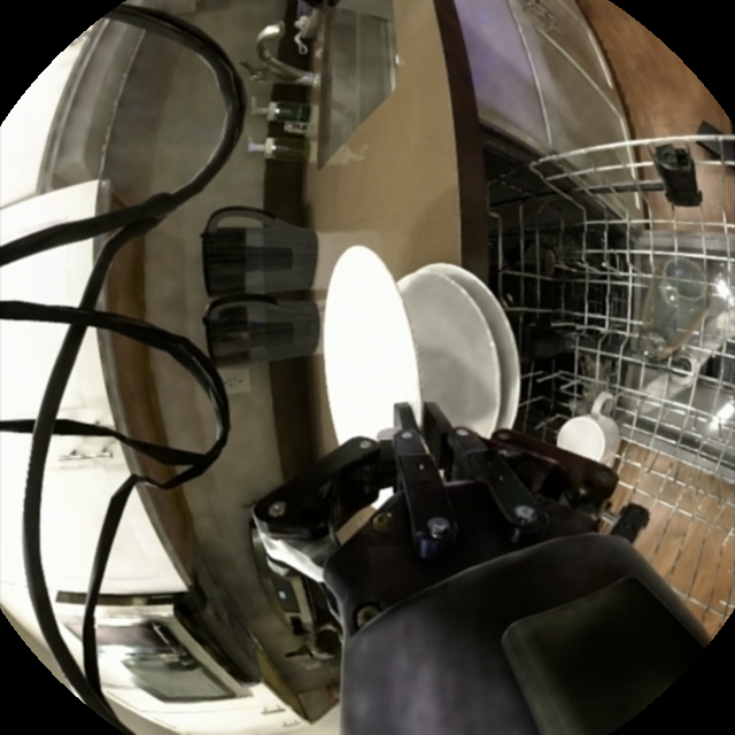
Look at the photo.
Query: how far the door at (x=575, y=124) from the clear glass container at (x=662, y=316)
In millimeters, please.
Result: 425
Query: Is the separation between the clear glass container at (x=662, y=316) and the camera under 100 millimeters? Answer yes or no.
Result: No.
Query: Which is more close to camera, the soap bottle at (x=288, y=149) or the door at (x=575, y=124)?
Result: door
